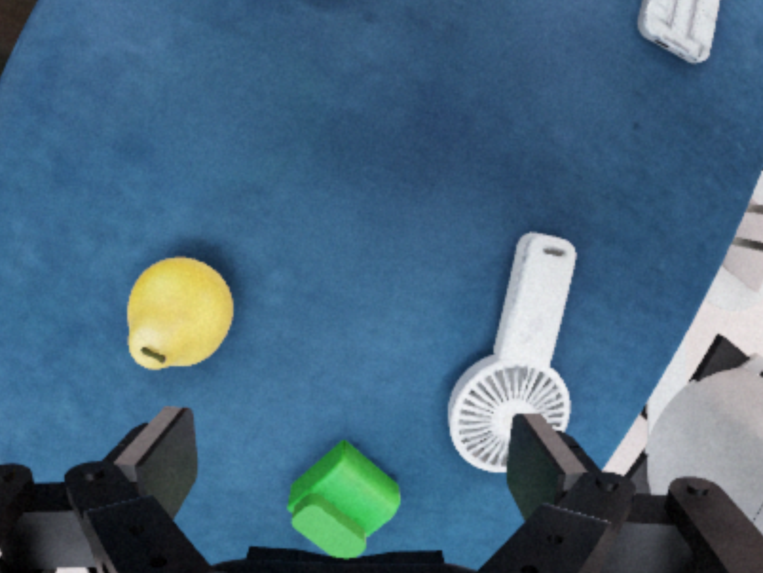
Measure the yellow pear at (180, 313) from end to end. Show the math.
Physical size ≈ 7.0 cm
Edges: (180, 258), (180, 366)
Size in pixels = 366 - 258 = 108 px
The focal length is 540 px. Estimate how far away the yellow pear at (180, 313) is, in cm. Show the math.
Distance = focal length × physical size / size in pixels = 540 × 7.0 / 108 = 35.0 cm
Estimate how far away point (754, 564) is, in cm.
6.2
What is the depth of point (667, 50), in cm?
36.1
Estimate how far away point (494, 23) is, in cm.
35.7
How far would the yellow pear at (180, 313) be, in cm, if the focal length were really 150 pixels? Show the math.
Distance = focal length × physical size / size in pixels = 150 × 7.0 / 108 = 9.7 cm
